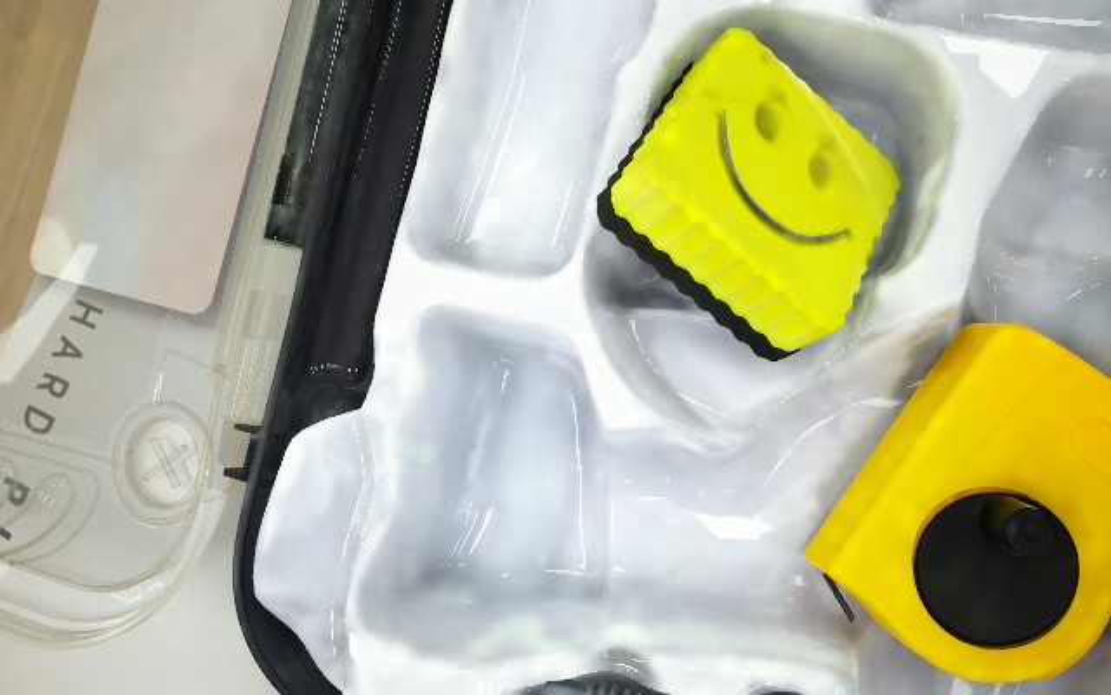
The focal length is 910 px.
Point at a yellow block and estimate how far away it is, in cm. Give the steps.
Pixel: (754, 219)
Endpoints: (654, 112), (860, 282)
Span in the image = sqrt((860 - 654)**2 + (282 - 112)**2) = 267 px
Real span ~ 5.4 cm
Depth = focal length * real span / span in the image = 910 * 5.4 / 267 = 18.4 cm
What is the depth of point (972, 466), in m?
0.17
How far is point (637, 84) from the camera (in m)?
0.19
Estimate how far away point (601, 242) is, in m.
0.19
